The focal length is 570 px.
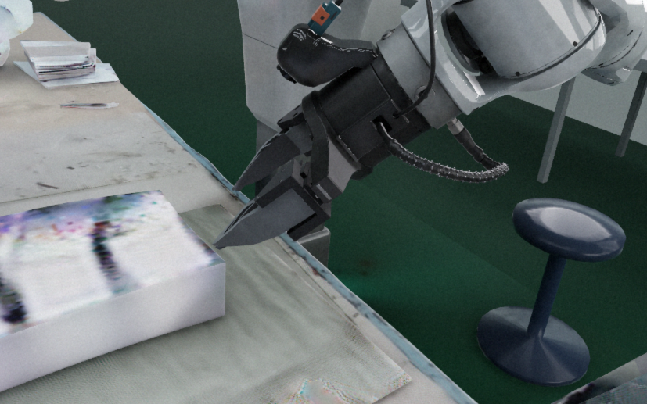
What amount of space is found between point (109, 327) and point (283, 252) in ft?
0.89

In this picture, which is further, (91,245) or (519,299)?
(519,299)

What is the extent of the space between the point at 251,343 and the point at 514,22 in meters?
0.44

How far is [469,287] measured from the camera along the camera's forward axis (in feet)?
6.56

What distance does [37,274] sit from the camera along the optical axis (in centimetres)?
62.3

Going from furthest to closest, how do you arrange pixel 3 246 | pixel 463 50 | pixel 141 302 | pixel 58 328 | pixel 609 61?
pixel 3 246 → pixel 141 302 → pixel 58 328 → pixel 609 61 → pixel 463 50

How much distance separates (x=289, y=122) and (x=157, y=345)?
30.1 centimetres

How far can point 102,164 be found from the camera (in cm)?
100.6

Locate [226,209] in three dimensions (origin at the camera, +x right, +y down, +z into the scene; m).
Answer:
(-0.147, 0.012, 0.887)

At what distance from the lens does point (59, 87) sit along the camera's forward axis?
1.33 metres

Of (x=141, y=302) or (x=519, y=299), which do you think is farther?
(x=519, y=299)

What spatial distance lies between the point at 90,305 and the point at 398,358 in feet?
1.05

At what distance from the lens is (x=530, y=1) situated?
0.33 metres

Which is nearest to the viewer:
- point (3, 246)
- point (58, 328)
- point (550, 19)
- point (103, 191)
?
point (550, 19)

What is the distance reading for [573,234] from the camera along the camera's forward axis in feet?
4.85

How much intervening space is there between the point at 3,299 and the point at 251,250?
301 mm

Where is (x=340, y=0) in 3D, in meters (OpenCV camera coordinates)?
(0.012, -0.131, 0.369)

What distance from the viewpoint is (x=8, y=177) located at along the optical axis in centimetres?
93.8

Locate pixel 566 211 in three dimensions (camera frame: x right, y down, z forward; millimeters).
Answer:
(696, 27, 1596)

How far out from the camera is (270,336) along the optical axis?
25.25 inches

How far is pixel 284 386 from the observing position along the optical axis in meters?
0.58

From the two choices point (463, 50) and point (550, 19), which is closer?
point (550, 19)

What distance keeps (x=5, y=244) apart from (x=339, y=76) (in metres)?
0.48
